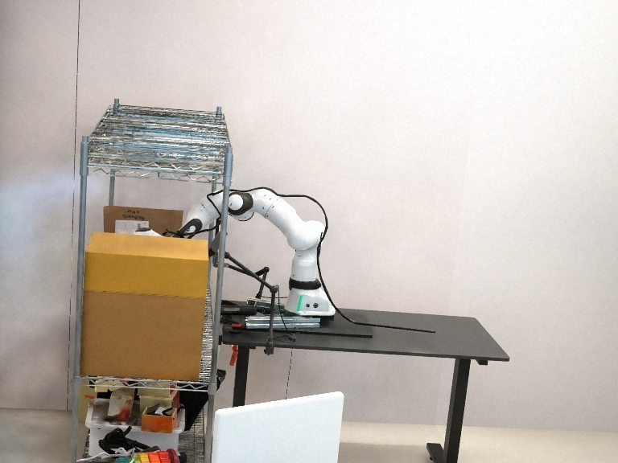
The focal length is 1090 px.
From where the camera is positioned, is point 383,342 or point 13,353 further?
point 13,353

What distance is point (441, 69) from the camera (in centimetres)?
534.4

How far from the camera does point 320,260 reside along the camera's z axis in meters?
5.488

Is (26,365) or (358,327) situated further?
(26,365)

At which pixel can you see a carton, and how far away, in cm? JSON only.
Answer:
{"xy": [178, 274], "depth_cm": 399.0}

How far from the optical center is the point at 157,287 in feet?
13.102

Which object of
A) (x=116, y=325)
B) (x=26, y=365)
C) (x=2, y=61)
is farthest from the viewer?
(x=26, y=365)

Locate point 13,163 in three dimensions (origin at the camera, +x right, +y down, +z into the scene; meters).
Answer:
(-1.417, -0.326, 5.212)

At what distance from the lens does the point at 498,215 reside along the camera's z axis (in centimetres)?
554.1

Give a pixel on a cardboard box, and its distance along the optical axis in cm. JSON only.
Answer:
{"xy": [110, 339], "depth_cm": 401.8}

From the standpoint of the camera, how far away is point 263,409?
2.994 meters

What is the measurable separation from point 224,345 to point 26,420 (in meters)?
1.033

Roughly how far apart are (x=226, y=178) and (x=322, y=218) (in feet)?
5.222

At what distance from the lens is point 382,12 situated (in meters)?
5.251

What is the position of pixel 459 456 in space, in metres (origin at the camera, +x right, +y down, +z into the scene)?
(0.741, 1.114, 5.370)

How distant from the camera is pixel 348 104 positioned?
5331 millimetres

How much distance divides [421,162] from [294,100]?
71.1 centimetres

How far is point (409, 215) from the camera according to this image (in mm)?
5488

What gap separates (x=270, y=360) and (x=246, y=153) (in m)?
1.080
